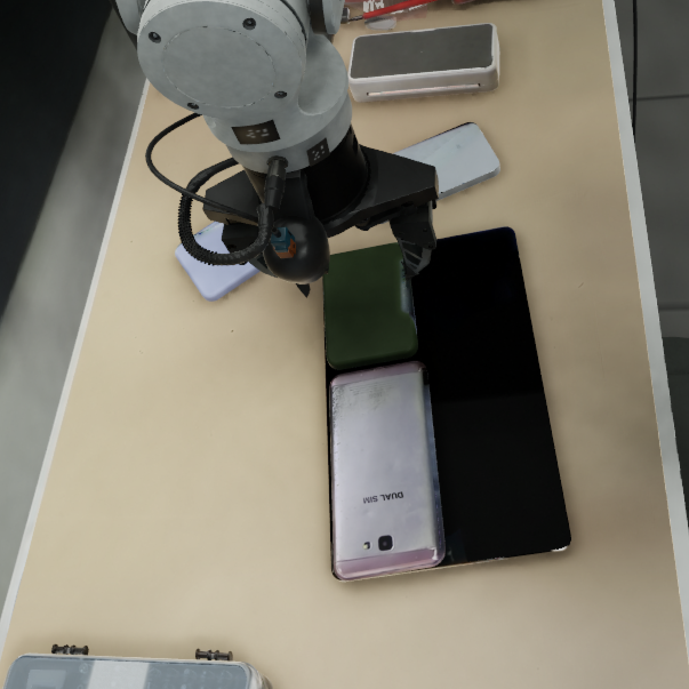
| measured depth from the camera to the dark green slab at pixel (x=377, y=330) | 66 cm |
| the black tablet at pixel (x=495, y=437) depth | 61 cm |
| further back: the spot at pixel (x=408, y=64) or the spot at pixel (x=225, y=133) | the spot at pixel (x=408, y=64) |
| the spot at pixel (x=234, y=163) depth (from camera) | 55 cm |
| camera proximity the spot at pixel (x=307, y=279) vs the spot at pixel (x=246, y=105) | the spot at pixel (x=246, y=105) |
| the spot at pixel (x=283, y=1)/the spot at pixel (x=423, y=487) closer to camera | the spot at pixel (x=283, y=1) |
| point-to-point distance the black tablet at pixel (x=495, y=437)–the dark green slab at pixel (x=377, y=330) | 12 cm |
